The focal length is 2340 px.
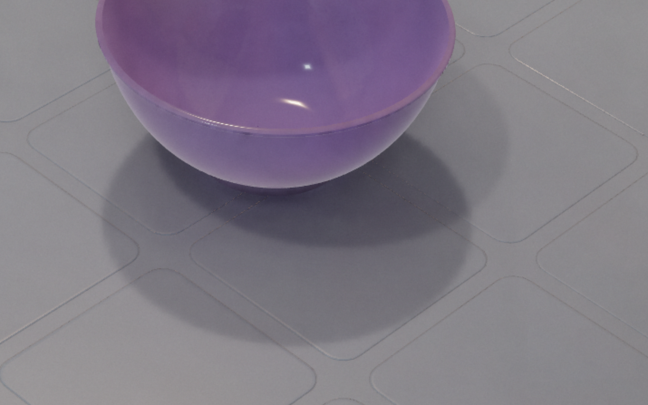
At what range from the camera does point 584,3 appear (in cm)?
113.0

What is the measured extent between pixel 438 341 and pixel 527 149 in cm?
13.3

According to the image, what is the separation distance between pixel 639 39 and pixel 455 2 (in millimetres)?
90

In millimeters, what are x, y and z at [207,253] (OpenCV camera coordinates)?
(-49, 21, 981)

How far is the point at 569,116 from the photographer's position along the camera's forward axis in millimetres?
1062

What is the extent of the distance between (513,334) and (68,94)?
0.242 metres

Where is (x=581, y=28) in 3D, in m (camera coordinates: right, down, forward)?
(0.123, -0.083, 1.114)

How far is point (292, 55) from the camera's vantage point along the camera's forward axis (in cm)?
105.9

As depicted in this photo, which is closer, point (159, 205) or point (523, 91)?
point (159, 205)

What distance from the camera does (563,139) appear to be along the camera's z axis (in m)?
1.049

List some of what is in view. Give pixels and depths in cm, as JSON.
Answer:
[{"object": "purple bowl", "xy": [241, 25], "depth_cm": 105.8}]

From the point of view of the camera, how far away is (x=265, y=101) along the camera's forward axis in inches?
41.28

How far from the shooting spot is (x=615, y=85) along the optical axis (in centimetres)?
108.1

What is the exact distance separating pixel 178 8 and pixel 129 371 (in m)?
0.194

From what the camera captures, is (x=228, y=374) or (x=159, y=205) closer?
(x=228, y=374)

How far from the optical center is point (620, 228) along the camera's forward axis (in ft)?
3.297

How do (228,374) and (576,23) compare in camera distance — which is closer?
(228,374)

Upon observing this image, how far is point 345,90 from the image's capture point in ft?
3.434
